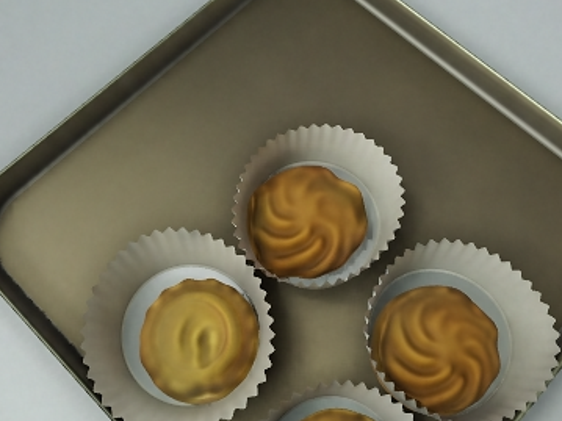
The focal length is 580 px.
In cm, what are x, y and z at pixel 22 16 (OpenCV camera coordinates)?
(-11.1, -8.3, 25.0)

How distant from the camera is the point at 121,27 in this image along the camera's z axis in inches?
9.78

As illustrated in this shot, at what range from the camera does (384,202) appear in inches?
8.23

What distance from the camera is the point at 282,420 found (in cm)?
19.2

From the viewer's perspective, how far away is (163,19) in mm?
250

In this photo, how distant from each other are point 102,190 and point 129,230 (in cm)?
2.0

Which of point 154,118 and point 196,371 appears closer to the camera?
point 196,371

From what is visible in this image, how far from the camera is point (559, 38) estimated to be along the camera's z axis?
0.247 m

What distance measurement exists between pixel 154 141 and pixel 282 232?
2.64 inches

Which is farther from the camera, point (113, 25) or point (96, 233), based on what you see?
point (113, 25)

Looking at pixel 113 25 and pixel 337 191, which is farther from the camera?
pixel 113 25

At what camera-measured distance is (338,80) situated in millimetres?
239

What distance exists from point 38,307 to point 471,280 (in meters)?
0.155

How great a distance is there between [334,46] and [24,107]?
13.0 cm

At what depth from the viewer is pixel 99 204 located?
220mm

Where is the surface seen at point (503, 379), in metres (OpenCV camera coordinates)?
(0.075, 0.057, 0.196)

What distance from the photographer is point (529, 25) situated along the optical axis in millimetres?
249
